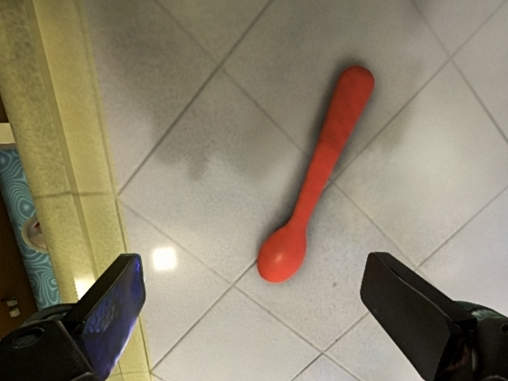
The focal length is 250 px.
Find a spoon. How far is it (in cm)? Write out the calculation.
Position in the image: (285, 247)
Edges: (269, 281), (367, 69)
Size in the image = √((367 - 269)² + (281 - 69)²) = 234 px
Physical size ≈ 15.5 cm
Distance = focal length × physical size / size in the image = 250 × 15.5 / 234 = 16.6 cm
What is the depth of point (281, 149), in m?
0.169
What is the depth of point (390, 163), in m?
0.178
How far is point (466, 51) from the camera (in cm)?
16.2
